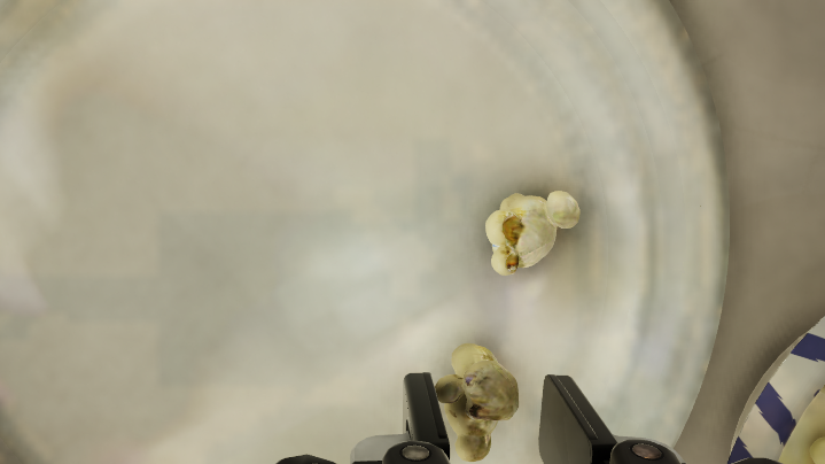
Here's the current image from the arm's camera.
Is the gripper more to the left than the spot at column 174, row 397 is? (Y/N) N
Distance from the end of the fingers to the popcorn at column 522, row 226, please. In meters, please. 0.046 m
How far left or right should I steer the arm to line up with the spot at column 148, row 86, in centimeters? Left by 8.1 cm
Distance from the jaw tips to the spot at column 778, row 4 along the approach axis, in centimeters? 3.6 cm
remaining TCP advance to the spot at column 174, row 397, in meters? 0.011 m
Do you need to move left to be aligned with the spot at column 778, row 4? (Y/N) N
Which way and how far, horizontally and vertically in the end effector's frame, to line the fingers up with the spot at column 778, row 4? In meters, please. Right by 0.081 m and up by 0.099 m
